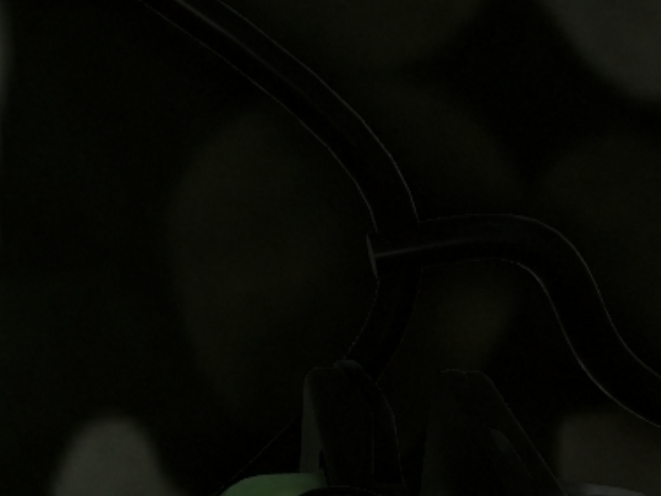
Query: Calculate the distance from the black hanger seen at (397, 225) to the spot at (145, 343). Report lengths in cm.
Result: About 3.8 cm apart.
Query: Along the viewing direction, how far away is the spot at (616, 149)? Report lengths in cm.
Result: The depth is 18.1 cm.
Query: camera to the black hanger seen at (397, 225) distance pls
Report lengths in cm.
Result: Estimated at 16.9 cm.
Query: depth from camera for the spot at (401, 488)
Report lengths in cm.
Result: Its depth is about 13.3 cm.
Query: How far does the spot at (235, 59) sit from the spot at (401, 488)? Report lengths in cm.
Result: Roughly 5.8 cm in a straight line.
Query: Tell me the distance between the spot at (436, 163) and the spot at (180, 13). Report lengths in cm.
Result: Roughly 4.1 cm.
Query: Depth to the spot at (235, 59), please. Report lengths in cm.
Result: Its depth is about 16.2 cm.
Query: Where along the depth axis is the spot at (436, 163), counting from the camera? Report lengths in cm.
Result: Its depth is about 17.7 cm.
